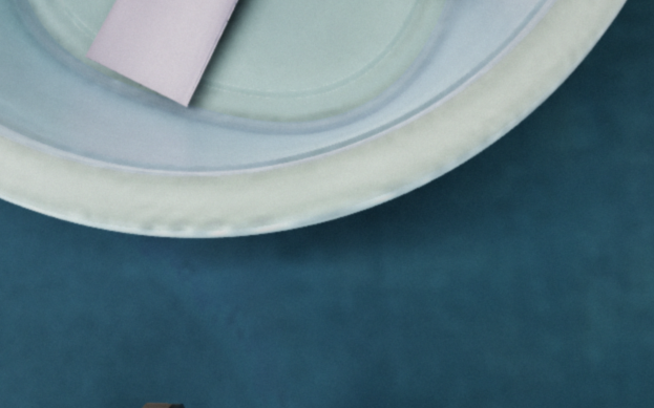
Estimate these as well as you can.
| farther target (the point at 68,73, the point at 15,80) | the point at 68,73 |
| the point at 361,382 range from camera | 0.27 m |
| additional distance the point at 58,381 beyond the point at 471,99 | 0.09 m |
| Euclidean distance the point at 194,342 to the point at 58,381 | 0.05 m |
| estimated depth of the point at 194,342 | 0.27 m |
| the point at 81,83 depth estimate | 0.26 m |
